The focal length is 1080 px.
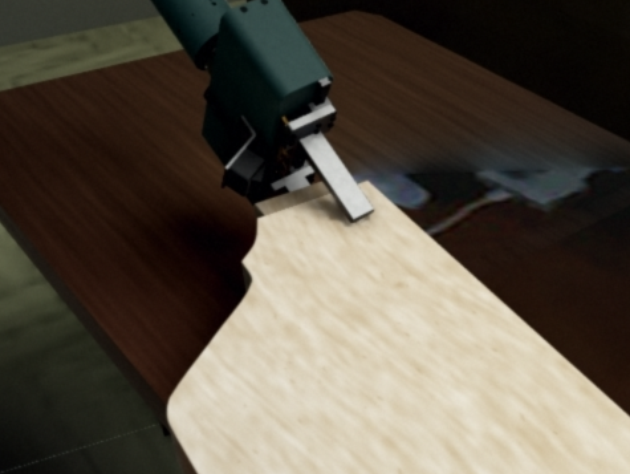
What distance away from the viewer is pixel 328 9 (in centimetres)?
133.8

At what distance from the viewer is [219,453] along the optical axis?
1.825 ft

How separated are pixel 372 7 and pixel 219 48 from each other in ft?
1.780

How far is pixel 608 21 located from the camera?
943mm

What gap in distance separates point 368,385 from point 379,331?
0.153 feet

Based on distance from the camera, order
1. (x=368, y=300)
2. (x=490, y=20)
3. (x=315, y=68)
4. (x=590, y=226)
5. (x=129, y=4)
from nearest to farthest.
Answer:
(x=368, y=300)
(x=315, y=68)
(x=590, y=226)
(x=490, y=20)
(x=129, y=4)

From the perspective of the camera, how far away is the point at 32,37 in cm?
221.7

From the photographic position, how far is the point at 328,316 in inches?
25.24

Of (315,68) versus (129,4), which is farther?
(129,4)

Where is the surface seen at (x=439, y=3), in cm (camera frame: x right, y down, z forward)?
(13.2, -24.7, 114.1)

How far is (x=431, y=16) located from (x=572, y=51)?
0.211 meters

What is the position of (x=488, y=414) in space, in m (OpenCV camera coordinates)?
(0.091, 0.093, 0.561)

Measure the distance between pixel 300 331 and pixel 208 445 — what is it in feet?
0.328

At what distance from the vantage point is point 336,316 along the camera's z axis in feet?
2.102

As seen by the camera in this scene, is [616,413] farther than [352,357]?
No

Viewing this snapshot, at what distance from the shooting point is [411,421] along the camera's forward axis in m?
0.563

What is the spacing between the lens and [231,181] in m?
0.748

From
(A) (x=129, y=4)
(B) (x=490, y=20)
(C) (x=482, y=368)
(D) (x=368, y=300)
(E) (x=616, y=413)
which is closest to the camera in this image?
(E) (x=616, y=413)

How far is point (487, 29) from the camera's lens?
3.571 feet

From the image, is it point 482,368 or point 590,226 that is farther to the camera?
point 590,226

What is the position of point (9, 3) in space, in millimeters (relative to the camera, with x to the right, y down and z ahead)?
(-603, -462, 2165)

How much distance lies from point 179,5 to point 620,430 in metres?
0.442

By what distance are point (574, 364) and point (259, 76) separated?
0.278 m
